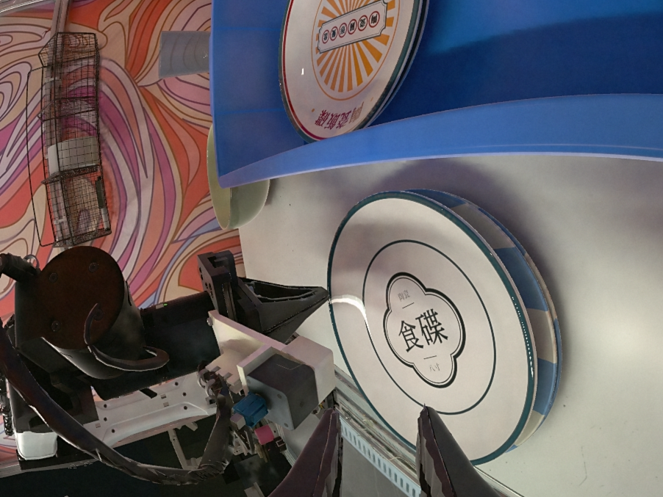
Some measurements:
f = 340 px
To be level with the white plate at x=400, y=280, the gripper must still advance 14.6 cm.
To line the gripper up with the spot at x=570, y=42, it should move 9.0 cm to the right and 13.0 cm up.
Distance from the claw tips to the spot at x=492, y=404 is estimated at 12.1 cm.
The axial distance from the jaws to the spot at x=570, y=42 is 8.4 cm.
The side offset from the fingertips to the white plate at x=400, y=280 works out to 1.8 cm to the right.
